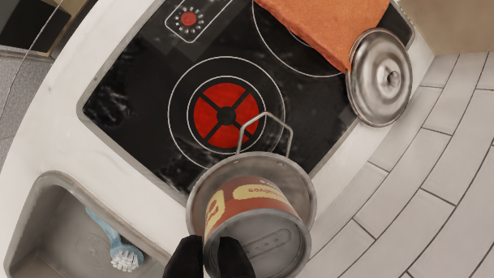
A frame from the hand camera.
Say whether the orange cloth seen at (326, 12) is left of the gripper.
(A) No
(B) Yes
A
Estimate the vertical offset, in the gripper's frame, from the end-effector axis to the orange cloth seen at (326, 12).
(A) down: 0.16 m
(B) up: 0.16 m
B
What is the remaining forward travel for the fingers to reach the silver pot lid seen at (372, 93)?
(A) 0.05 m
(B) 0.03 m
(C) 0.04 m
A
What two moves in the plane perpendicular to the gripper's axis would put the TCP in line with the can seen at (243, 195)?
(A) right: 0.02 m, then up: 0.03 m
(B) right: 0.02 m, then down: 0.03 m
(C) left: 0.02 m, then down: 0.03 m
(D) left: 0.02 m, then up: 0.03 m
A
